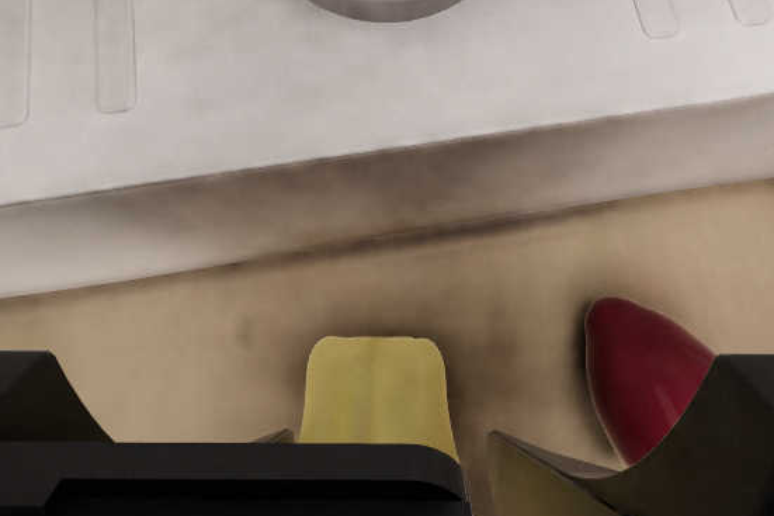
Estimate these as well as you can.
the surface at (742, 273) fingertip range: 14.1 centimeters.
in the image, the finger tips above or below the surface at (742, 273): Below.
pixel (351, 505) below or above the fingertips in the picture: Below.
